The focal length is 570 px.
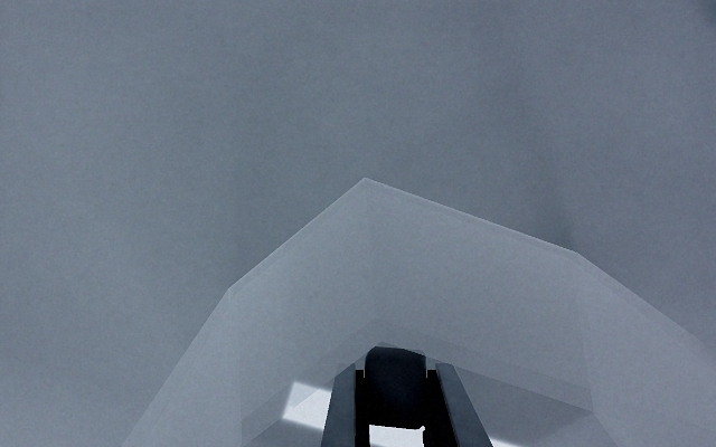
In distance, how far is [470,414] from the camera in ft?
0.389

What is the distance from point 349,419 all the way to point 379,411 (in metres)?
0.023

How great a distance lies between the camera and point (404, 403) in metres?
0.136

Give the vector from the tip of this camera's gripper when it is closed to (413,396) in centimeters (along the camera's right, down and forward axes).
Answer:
(0.4, -0.5, -0.5)

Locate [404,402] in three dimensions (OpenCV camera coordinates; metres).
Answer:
(0.011, 0.043, 0.136)

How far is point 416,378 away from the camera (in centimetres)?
13.4

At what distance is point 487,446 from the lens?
108 mm

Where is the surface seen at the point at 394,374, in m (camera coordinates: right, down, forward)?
(0.009, 0.036, 0.135)

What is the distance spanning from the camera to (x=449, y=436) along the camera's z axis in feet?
0.369

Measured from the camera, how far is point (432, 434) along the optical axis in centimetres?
12.4

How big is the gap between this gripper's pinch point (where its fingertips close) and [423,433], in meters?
0.009

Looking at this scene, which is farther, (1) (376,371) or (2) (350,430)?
(1) (376,371)

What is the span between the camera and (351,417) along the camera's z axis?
0.385 feet

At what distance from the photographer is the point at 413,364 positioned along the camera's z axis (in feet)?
0.440

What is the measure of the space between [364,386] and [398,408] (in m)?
0.011

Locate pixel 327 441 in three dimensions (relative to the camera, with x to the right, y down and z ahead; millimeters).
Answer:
(-6, 42, 109)

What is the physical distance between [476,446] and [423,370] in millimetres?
29

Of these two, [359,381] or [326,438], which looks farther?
[359,381]

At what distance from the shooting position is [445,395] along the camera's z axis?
0.414ft

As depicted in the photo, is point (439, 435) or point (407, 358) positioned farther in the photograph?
point (407, 358)

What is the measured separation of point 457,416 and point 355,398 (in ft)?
0.074

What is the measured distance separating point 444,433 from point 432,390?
0.018 meters
